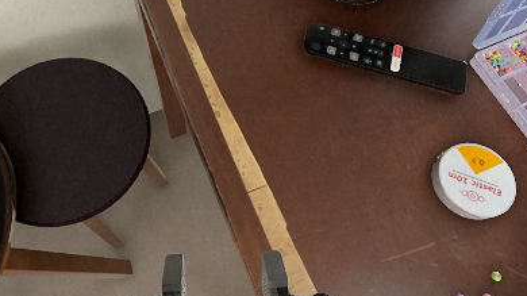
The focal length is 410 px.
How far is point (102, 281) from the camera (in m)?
1.051
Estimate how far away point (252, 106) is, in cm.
39.8
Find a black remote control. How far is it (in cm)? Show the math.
Location: (456, 75)
Endpoints: (304, 36), (466, 80)
Apparent size = √((466 − 304)² + (80 − 36)²) = 168 px
Physical size ≈ 16.1 cm
Depth = focal length × physical size / apparent size = 410 × 16.1 / 168 = 39.3 cm
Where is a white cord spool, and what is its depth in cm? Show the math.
Location: (483, 184)
Endpoints: (440, 198), (507, 164)
Apparent size = √((507 − 440)² + (198 − 164)²) = 75 px
Physical size ≈ 6.8 cm
Depth = focal length × physical size / apparent size = 410 × 6.8 / 75 = 37.2 cm
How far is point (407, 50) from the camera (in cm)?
40.6
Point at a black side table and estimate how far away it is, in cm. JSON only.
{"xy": [99, 141], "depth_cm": 65.1}
